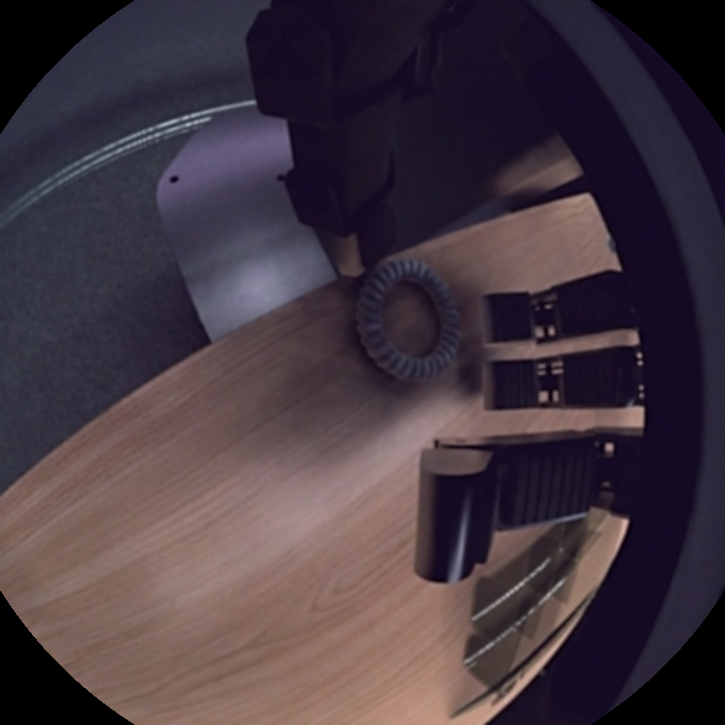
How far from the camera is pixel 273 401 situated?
10.1 centimetres

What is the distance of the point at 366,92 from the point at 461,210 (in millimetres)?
174

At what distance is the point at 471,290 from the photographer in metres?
0.15

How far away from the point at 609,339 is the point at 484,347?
0.828 ft

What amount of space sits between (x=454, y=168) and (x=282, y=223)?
0.747 ft

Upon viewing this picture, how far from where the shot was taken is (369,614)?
4.29 inches

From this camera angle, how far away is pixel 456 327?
0.13m

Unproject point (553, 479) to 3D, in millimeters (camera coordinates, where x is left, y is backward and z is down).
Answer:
(-50, -62, 30)

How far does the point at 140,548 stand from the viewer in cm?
7.2

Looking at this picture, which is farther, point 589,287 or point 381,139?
point 589,287

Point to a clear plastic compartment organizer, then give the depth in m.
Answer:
[510, 618], 0.107 m

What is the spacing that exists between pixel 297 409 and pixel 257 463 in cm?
2.5

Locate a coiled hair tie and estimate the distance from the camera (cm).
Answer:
(391, 269), 11.5 cm

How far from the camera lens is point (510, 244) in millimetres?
173

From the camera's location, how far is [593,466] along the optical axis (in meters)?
0.06

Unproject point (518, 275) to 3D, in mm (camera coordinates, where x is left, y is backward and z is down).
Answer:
(-105, -174, -59)

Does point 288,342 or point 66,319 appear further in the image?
point 66,319

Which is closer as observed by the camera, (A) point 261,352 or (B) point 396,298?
(A) point 261,352

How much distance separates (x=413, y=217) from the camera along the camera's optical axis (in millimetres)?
234
